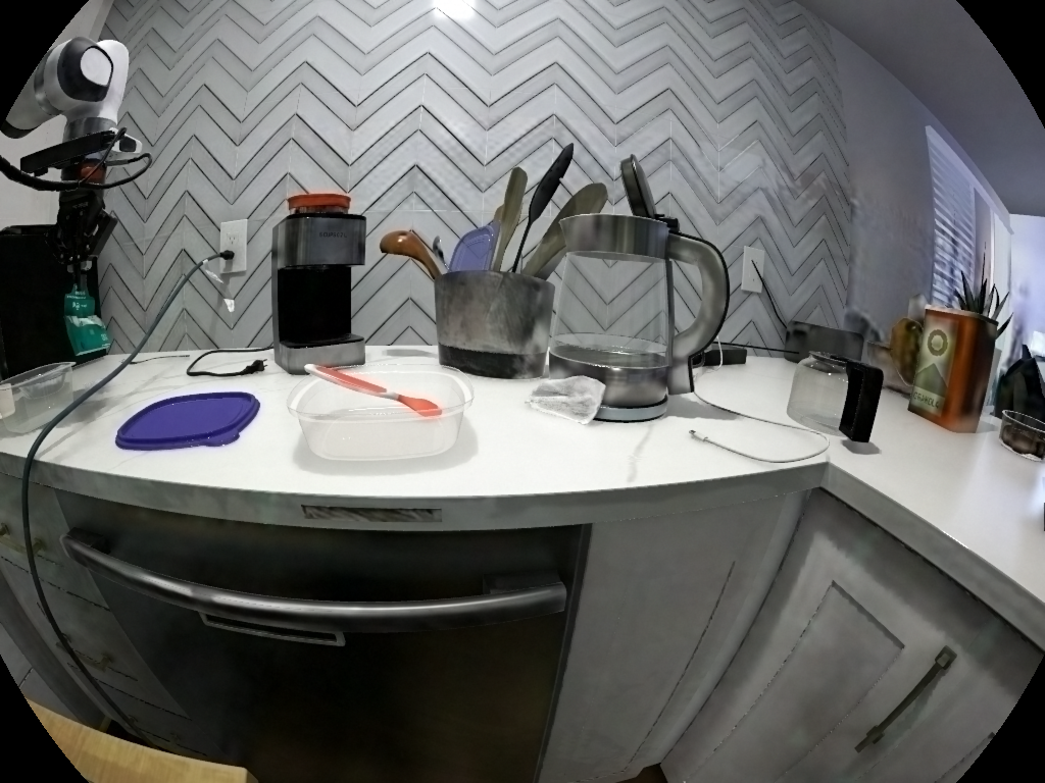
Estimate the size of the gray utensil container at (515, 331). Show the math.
Actual size ~ 16.0 cm
Edge pixels: (483, 377), (496, 270)
Apparent size = sqrt((496 - 483)**2 + (377 - 270)**2) = 108 px
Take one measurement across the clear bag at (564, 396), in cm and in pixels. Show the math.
Actual size ~ 4.7 cm
Edge pixels: (558, 416), (571, 377)
Apparent size = sqrt((571 - 558)**2 + (416 - 377)**2) = 41 px
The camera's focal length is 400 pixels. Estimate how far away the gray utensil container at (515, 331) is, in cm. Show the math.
Distance = focal length * actual size / apparent size = 400 * 16.0 / 108 = 59.3 cm
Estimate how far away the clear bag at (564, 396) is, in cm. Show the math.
Distance = focal length * actual size / apparent size = 400 * 4.7 / 41 = 45.9 cm
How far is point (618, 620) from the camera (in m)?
0.37
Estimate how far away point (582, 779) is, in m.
0.52
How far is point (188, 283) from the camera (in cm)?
71.7
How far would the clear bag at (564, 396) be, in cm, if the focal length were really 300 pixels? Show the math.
Distance = focal length * actual size / apparent size = 300 * 4.7 / 41 = 34.4 cm
